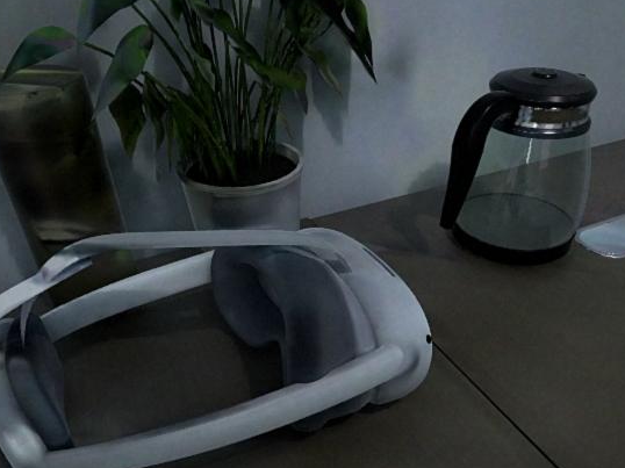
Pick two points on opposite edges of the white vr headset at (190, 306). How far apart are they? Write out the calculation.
Physical size ≈ 14.3 cm
Opposite edges: (173, 231), (224, 445)
Size in the image = sqrt((224 - 173)^2 + (445 - 231)^2) = 220 px
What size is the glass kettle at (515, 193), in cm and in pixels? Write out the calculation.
Physical size ≈ 18.7 cm
Opposite edges: (504, 264), (536, 67)
Size in the image = sqrt((536 - 504)^2 + (264 - 67)^2) = 200 px
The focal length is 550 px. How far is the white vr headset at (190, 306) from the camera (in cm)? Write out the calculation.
Depth = focal length * physical size / size in the image = 550 * 14.3 / 220 = 35.8 cm
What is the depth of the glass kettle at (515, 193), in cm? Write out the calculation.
Depth = focal length * physical size / size in the image = 550 * 18.7 / 200 = 51.4 cm
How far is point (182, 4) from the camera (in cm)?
38.8
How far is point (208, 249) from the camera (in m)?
0.511
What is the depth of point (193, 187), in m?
0.463
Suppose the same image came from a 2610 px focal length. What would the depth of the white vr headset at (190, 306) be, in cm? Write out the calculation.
Depth = focal length * physical size / size in the image = 2610 * 14.3 / 220 = 169.7 cm
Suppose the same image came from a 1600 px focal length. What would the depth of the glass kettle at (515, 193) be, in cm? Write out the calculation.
Depth = focal length * physical size / size in the image = 1600 * 18.7 / 200 = 149.6 cm
